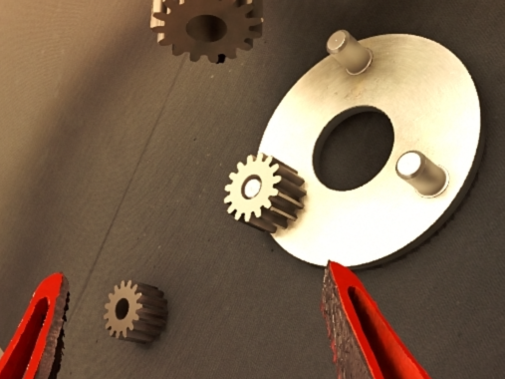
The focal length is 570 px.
1. Is the silver carrier plate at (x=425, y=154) on the gripper's right or left side?
To reach the silver carrier plate, the hand has to go right.
2. Fingertips to the planetary gear at (x=130, y=324), what's the distance?
Right now, the planetary gear at (x=130, y=324) is 0.234 m from the gripper tips.
3. Which direction and how far sideways to align the fingertips with the silver planetary gear at (x=264, y=215)?
Seen from the wrist camera, the silver planetary gear at (x=264, y=215) is offset from the fingertips by 0.041 m to the right.
4. From the tips of the fingers, how far forward along the approach axis is the silver carrier plate?
Moving straight along its axis, the tool tip reaches the level of the silver carrier plate after 0.130 m.
